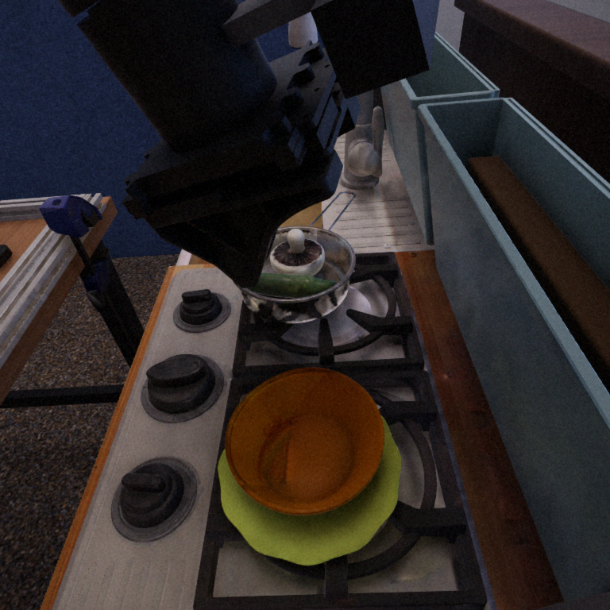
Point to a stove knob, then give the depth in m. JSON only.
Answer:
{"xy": [189, 381], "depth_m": 0.294}

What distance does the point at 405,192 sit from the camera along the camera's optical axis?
52.0 centimetres

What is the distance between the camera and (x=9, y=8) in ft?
2.999

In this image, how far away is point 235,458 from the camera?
213 millimetres

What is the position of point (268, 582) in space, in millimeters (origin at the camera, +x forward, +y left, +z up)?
(215, 18, -139)

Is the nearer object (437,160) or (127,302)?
(437,160)

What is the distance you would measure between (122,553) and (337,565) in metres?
0.117

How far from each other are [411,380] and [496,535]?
99 mm

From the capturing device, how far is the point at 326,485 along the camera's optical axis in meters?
0.221

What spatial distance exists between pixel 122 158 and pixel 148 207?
1079 millimetres

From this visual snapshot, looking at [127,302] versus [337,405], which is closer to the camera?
[337,405]

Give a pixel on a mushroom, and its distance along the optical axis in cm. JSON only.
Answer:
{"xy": [287, 258], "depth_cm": 34.1}

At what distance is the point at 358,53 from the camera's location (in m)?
0.118

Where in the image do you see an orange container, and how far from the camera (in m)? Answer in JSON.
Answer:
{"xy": [327, 460], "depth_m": 0.231}

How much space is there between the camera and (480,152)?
0.908ft

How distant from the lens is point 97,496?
0.835ft

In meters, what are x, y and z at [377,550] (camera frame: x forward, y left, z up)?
(0.222, -0.038, -0.127)

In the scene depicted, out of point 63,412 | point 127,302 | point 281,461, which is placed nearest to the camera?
point 281,461

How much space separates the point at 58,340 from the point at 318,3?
1235mm

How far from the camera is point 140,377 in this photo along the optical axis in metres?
0.320
